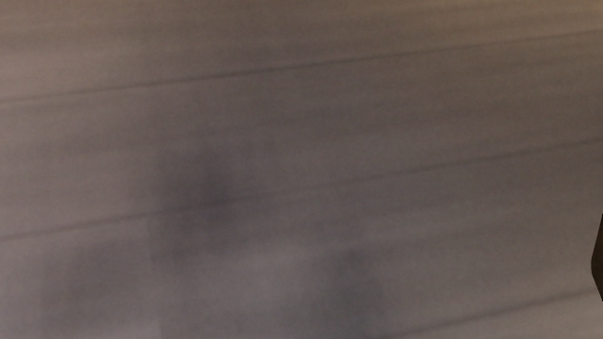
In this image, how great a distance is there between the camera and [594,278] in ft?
0.242

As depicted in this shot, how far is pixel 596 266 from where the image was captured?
2.89 inches

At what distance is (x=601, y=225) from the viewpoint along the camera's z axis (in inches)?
2.84

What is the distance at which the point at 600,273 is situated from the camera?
72 mm

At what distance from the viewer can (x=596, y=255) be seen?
73 mm
